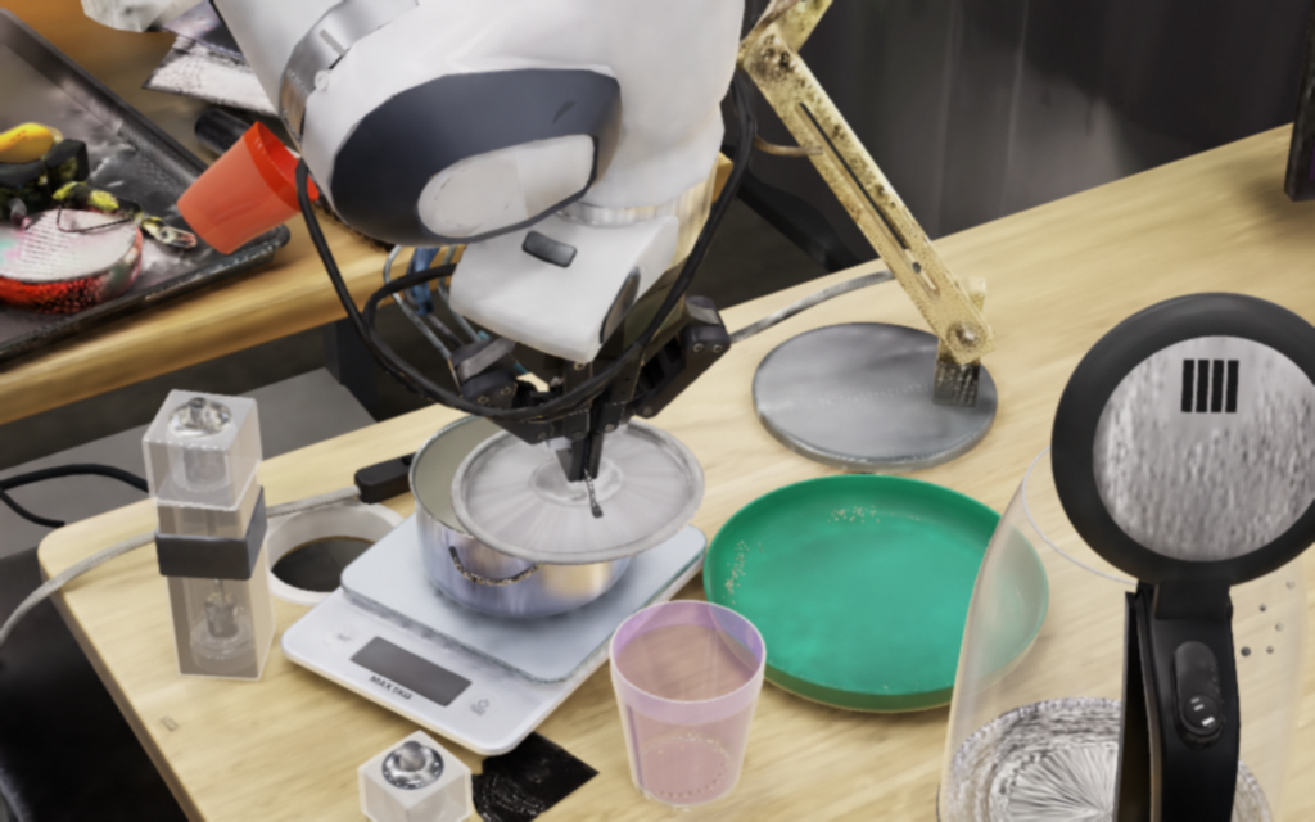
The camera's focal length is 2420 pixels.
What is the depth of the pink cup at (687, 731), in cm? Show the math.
Physical span ≈ 10.3 cm
Endpoints: (687, 600), (687, 811)
Span in pixels = 811 - 600 = 211 px
Distance from the camera = focal length · physical span / span in pixels = 2420 · 10.3 / 211 = 118.1 cm
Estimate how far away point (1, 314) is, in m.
1.685
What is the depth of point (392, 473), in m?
1.380
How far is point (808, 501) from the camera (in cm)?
137.2
